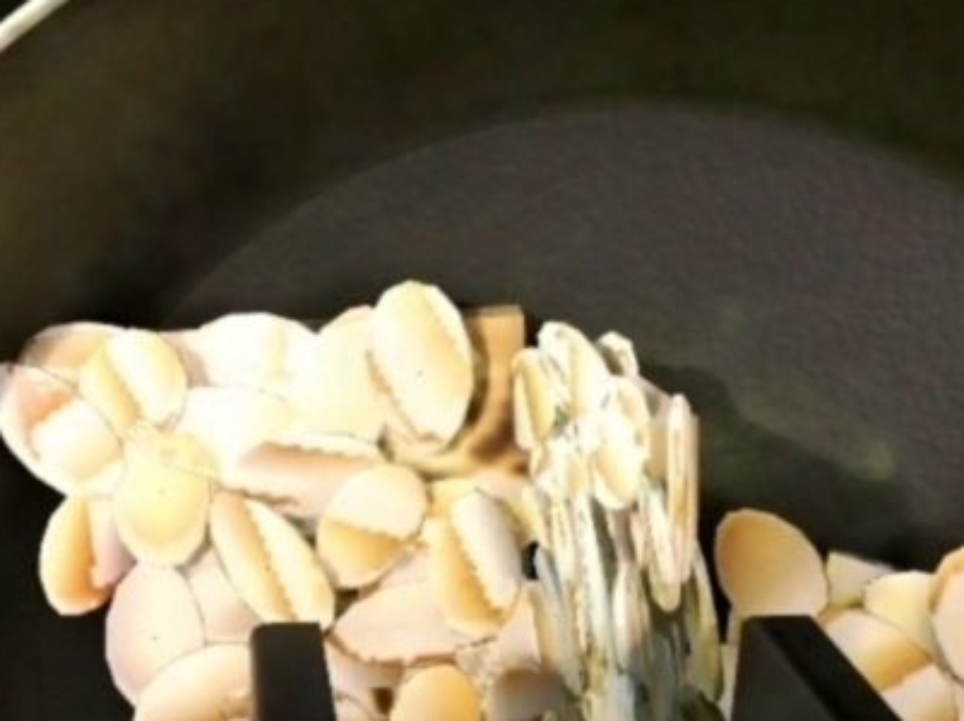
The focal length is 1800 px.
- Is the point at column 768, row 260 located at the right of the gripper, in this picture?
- Yes.
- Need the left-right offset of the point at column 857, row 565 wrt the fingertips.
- Right by 4 cm.
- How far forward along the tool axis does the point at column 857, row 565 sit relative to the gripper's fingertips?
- 3 cm.
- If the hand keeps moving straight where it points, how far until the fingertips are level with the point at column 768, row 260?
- 4 cm.
